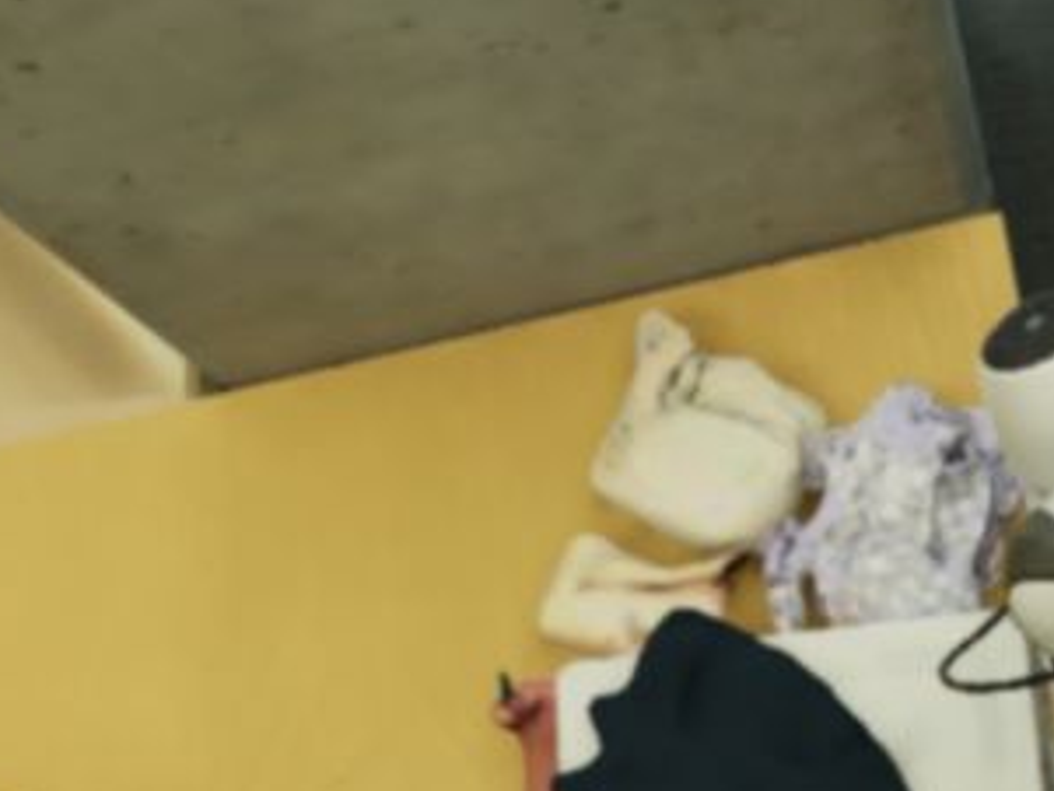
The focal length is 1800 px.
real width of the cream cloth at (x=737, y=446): 0.17 metres
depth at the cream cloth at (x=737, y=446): 1.50 metres
